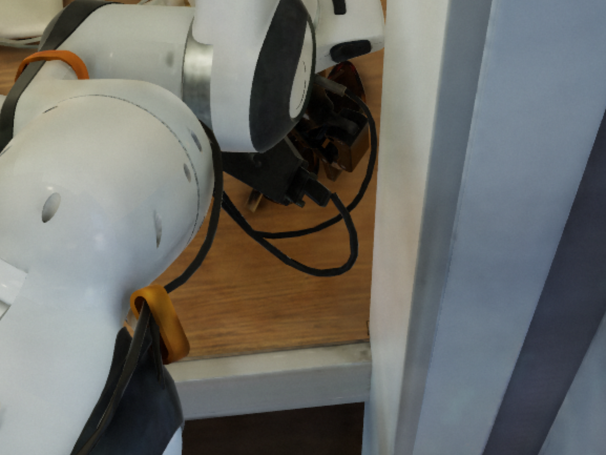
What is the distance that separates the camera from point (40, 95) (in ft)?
3.681

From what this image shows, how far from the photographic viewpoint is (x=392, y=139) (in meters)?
1.046

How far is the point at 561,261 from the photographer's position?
100.5 centimetres

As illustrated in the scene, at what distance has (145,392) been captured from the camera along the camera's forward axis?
95.1cm

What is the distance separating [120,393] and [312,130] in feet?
2.004

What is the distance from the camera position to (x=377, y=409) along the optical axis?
154.5cm

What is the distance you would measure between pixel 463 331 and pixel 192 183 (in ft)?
0.564

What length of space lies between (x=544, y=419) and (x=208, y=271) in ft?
1.124

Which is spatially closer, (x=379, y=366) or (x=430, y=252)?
(x=430, y=252)

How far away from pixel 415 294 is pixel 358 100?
0.426m

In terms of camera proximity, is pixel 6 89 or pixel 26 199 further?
pixel 6 89

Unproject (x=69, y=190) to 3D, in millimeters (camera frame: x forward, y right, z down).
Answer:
(963, -116, -18)

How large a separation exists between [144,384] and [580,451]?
1.319 feet

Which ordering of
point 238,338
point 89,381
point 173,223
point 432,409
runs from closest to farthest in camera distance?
point 89,381 < point 173,223 < point 432,409 < point 238,338

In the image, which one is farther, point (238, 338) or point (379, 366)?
point (238, 338)

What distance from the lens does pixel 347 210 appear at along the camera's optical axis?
1.376 metres

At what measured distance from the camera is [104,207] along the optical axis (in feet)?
3.170

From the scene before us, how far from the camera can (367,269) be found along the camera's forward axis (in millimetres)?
1572

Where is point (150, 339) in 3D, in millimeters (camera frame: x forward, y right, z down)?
(969, -76, 56)

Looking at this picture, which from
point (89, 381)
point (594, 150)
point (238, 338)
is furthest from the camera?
point (238, 338)

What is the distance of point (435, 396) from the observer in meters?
1.219

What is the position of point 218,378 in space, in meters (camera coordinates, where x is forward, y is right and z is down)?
(1.558, -0.068, 0.122)

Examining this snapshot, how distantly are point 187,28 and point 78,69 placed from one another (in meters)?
0.084
